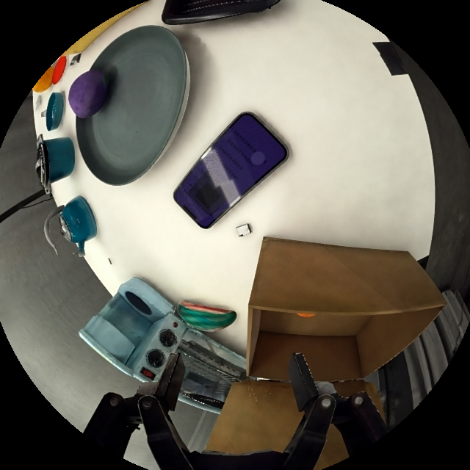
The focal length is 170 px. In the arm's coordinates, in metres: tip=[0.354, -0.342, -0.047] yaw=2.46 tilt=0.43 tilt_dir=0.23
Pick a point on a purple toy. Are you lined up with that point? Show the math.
Purple toy: pixel (93, 102)
Where the gripper would land: (248, 315)
Error right in the picture: about -0.253 m
Error up in the picture: about 0.230 m
Picture right, in the arm's axes = (cos(yaw), sin(yaw)) = (cos(2.46), sin(2.46)) = (-0.777, 0.630)
Picture up, in the arm's axes = (-sin(yaw), cos(yaw)) = (-0.630, -0.777)
Move = error right * picture right + error up * picture up = -0.253 * (-0.777, 0.630) + 0.230 * (-0.630, -0.777) = (0.052, -0.338) m
Target = tip + move = (0.354, -0.342) + (0.052, -0.338) = (0.406, -0.680) m
Distance to move = sqrt(0.052^2 + (-0.338)^2) = 0.342 m
Lined up (within 0.02 m)? 0.342 >= 0.02, so no
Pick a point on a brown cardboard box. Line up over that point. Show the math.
Brown cardboard box: pixel (346, 330)
Where the gripper would land: (248, 315)
Error right in the picture: about 0.202 m
Error up in the picture: about -0.186 m
Picture right, in the arm's axes = (cos(yaw), sin(yaw)) = (cos(2.46), sin(2.46)) = (-0.777, 0.630)
Picture up, in the arm's axes = (-sin(yaw), cos(yaw)) = (-0.630, -0.777)
Move = error right * picture right + error up * picture up = 0.202 * (-0.777, 0.630) + (-0.186) * (-0.630, -0.777) = (-0.040, 0.272) m
Target = tip + move = (0.354, -0.342) + (-0.040, 0.272) = (0.314, -0.070) m
Distance to move = sqrt((-0.040)^2 + 0.272^2) = 0.275 m
Lined up before moving (within 0.02 m)? 0.275 >= 0.02, so no
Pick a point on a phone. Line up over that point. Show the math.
Phone: pixel (214, 171)
Where the gripper would land: (248, 315)
Error right in the picture: about -0.064 m
Error up in the picture: about 0.095 m
Picture right, in the arm's axes = (cos(yaw), sin(yaw)) = (cos(2.46), sin(2.46)) = (-0.777, 0.630)
Picture up, in the arm's axes = (-sin(yaw), cos(yaw)) = (-0.630, -0.777)
Move = error right * picture right + error up * picture up = -0.064 * (-0.777, 0.630) + 0.095 * (-0.630, -0.777) = (-0.010, -0.114) m
Target = tip + move = (0.354, -0.342) + (-0.010, -0.114) = (0.344, -0.456) m
Distance to move = sqrt((-0.010)^2 + (-0.114)^2) = 0.114 m
Lined up before moving (within 0.02 m)? 0.114 >= 0.02, so no
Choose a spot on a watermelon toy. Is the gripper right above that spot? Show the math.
Watermelon toy: pixel (219, 322)
Where the gripper would land: (248, 315)
Error right in the picture: about -0.066 m
Error up in the picture: about -0.172 m
Picture right, in the arm's axes = (cos(yaw), sin(yaw)) = (cos(2.46), sin(2.46)) = (-0.777, 0.630)
Picture up, in the arm's axes = (-sin(yaw), cos(yaw)) = (-0.630, -0.777)
Move = error right * picture right + error up * picture up = -0.066 * (-0.777, 0.630) + (-0.172) * (-0.630, -0.777) = (0.160, 0.092) m
Target = tip + move = (0.354, -0.342) + (0.160, 0.092) = (0.514, -0.250) m
Distance to move = sqrt(0.160^2 + 0.092^2) = 0.185 m
Lined up (within 0.02 m)? 0.185 >= 0.02, so no
